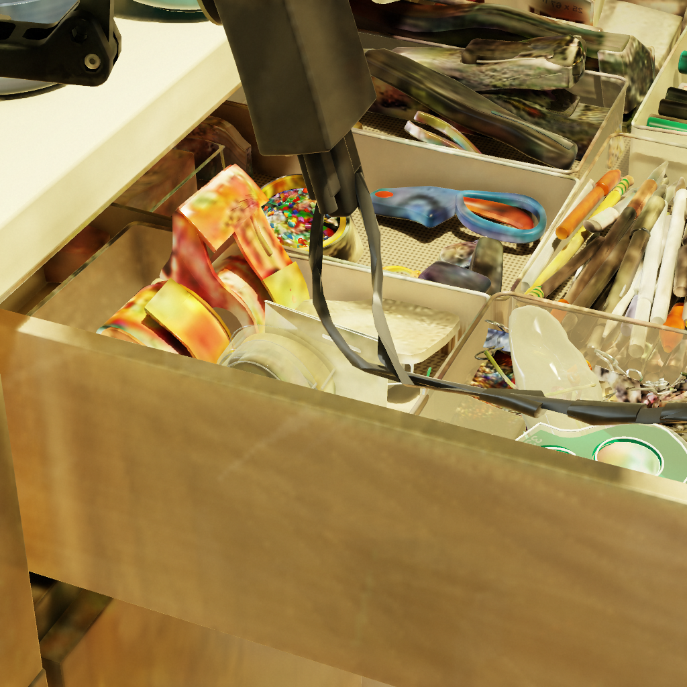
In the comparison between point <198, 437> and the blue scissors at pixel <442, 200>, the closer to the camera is point <198, 437>.
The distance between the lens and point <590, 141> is 114.0 cm.
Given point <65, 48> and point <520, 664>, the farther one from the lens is point <520, 664>.
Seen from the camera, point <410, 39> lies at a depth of 121.3 cm.
